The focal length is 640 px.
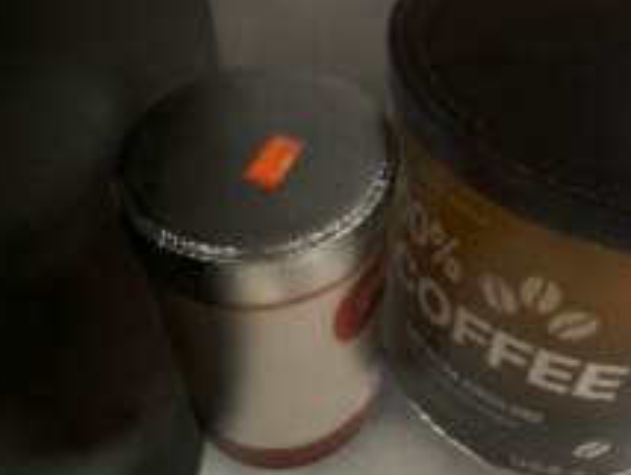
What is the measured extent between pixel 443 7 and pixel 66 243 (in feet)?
0.479

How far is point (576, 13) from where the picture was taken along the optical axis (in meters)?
0.213

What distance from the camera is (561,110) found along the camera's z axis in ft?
0.595

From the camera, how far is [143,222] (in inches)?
7.46

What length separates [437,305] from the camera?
235 mm

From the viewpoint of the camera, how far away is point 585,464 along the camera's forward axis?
0.266m

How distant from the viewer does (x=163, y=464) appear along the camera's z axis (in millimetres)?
302

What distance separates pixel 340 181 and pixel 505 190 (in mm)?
50

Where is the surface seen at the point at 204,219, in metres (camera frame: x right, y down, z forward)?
(-0.031, -0.007, 0.187)

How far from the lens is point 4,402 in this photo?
0.165 m

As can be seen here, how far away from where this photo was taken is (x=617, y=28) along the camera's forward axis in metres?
0.207

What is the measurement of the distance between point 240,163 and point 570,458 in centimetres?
17.4

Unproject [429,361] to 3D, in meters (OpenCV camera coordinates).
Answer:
(0.046, 0.047, 0.266)
